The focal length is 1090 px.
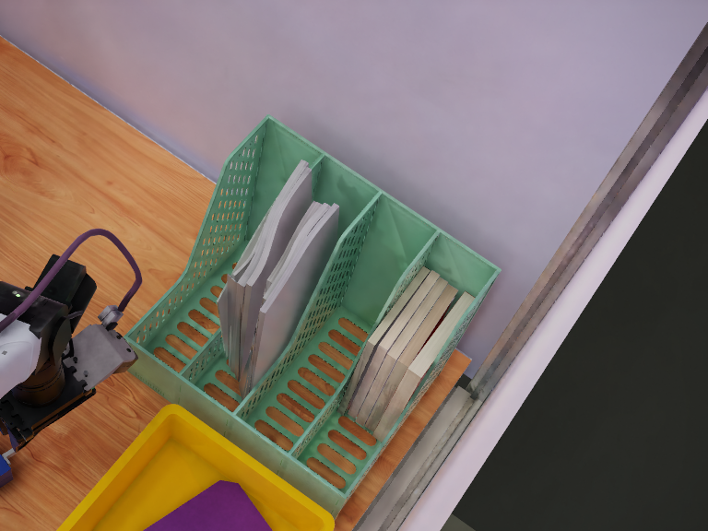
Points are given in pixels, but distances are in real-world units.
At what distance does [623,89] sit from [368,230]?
39.4cm

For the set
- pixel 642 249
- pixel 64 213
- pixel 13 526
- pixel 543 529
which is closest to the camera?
pixel 13 526

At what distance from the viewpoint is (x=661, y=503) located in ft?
7.43

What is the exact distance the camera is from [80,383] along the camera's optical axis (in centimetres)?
118.4

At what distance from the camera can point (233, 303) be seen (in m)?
1.21

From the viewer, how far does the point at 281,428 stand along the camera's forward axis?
1.38 m

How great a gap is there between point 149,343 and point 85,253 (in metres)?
0.16

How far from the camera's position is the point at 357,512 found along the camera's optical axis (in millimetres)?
1342

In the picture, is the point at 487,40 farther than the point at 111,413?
No

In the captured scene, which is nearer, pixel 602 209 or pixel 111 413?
pixel 602 209

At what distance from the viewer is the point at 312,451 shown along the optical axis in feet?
4.49

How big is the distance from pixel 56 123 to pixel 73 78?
0.300 feet

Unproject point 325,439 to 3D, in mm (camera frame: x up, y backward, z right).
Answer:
(-221, -1380, -36)

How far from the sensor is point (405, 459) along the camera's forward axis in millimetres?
1444

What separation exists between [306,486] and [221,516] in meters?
0.11

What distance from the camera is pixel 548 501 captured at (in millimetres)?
2221

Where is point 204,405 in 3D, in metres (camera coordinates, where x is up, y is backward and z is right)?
(-0.168, -1.308, -0.180)
